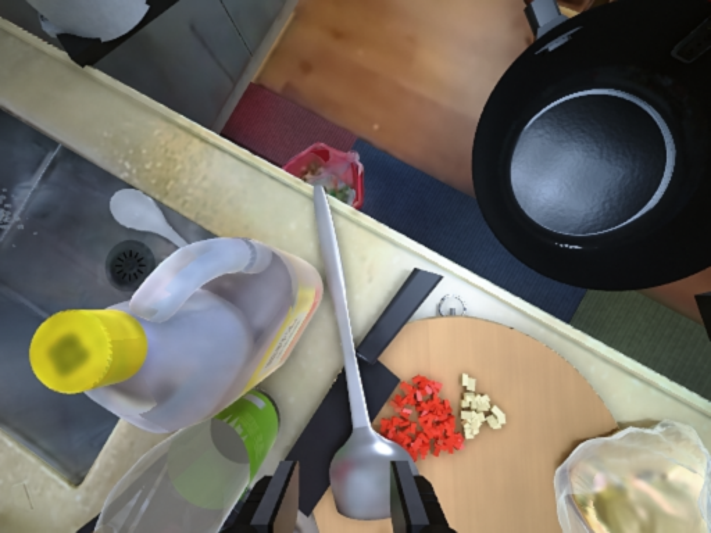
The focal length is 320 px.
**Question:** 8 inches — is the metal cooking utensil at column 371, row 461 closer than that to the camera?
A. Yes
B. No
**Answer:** B. No

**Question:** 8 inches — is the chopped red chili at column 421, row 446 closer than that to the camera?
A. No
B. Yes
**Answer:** A. No

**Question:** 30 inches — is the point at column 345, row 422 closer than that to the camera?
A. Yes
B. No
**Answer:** A. Yes

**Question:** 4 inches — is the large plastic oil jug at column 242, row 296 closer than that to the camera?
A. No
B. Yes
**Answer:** A. No

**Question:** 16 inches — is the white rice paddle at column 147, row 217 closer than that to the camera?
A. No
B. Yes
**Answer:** A. No

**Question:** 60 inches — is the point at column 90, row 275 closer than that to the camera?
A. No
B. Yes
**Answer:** B. Yes

